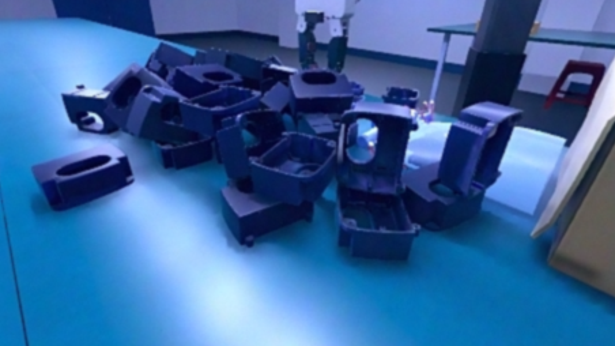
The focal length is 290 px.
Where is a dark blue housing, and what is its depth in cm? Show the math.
Position in the image: (466, 170)
Edge pixels: (459, 193), (494, 103)
Apparent size = √((494 − 459)² + (193 − 103)²) = 97 px
Physical size ≈ 8.3 cm
Distance = focal length × physical size ÷ apparent size = 290 × 8.3 ÷ 97 = 24.8 cm
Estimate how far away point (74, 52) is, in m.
1.018
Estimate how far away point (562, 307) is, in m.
0.208
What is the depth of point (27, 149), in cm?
39.2
